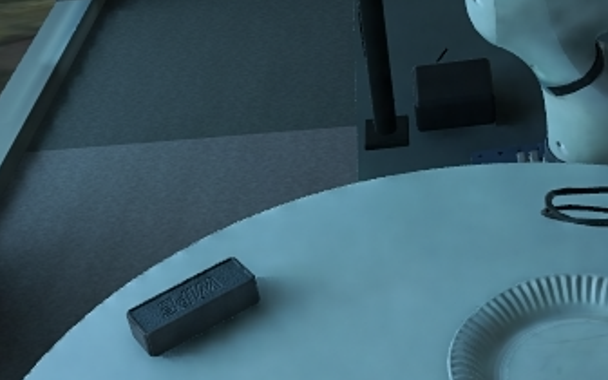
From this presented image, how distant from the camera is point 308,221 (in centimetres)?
122.4

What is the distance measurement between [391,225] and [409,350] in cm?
18.8

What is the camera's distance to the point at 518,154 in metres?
1.561

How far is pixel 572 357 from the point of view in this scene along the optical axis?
39.54 inches

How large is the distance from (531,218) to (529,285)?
12.9 centimetres

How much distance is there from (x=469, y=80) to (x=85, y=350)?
2.646 feet

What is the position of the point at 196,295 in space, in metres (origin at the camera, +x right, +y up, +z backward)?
(-0.103, -0.102, -1.103)

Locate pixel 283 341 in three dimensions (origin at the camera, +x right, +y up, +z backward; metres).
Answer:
(-0.019, -0.141, -1.077)

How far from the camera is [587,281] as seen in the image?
3.462 feet

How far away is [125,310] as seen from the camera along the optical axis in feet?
3.763

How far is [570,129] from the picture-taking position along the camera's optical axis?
1.252 m

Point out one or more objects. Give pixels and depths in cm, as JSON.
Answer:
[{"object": "black eraser block", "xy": [145, 319], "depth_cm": 108.5}]

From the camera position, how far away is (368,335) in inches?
41.99

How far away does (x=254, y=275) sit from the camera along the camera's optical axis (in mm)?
1112

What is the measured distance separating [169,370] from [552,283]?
14.06 inches
